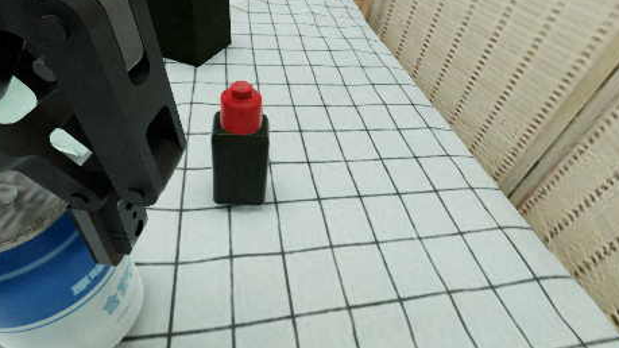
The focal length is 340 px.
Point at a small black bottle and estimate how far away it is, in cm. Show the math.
Position in the image: (229, 166)
Endpoints: (211, 157), (268, 160)
Apparent span = sqrt((268 - 211)^2 + (160 - 157)^2) = 57 px
Physical span ≈ 3.9 cm
Distance from the camera = focal length * physical span / apparent span = 340 * 3.9 / 57 = 23.3 cm
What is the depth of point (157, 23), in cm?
40.3
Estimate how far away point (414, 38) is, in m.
0.700
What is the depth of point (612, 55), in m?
0.417
